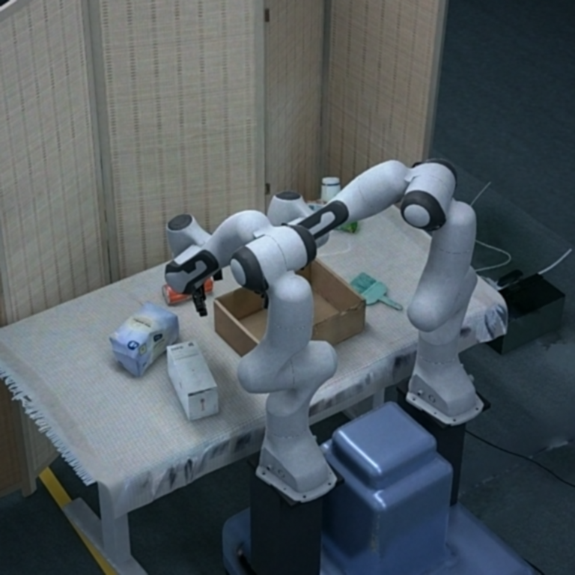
How long is the white box at 201,401 in reality in centimeters? Answer in a sentence.
=> Along its longest axis, the white box at 201,401 measures 22 cm.
